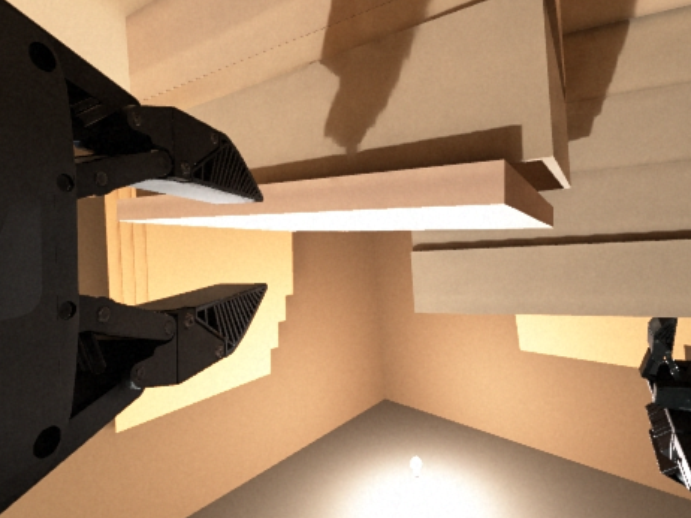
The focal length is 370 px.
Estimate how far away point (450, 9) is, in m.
0.197
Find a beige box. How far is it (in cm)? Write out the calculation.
Location: (657, 132)
Endpoints: (652, 90), (660, 164)
Size in the image = sqrt((660 - 652)**2 + (164 - 90)**2) = 74 px
Actual size ~ 8.1 cm
Distance = focal length * actual size / size in the image = 370 * 8.1 / 74 = 40.5 cm
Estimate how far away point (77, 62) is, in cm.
9.5
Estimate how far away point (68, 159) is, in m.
0.071
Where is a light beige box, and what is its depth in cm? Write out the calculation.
Location: (630, 292)
Endpoints: (586, 244), (586, 315)
Size in the image = 315 - 244 = 71 px
Actual size ~ 8.1 cm
Distance = focal length * actual size / size in the image = 370 * 8.1 / 71 = 42.2 cm
